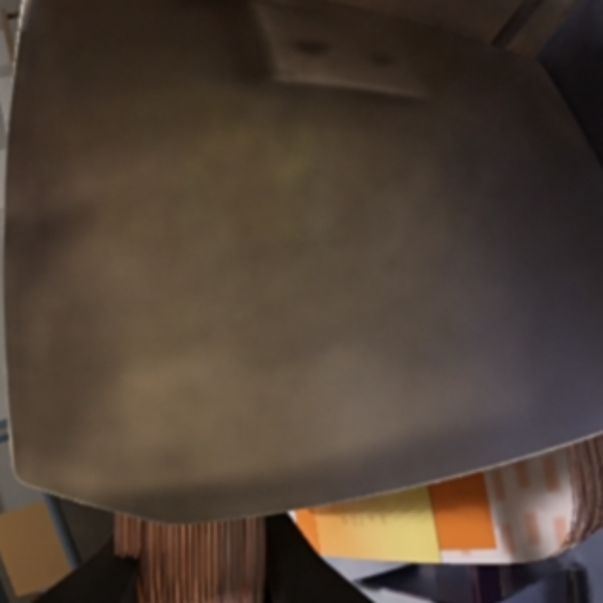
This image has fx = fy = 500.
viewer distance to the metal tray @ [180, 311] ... 0.074 m
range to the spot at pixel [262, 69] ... 0.101 m
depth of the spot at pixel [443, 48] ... 0.133 m
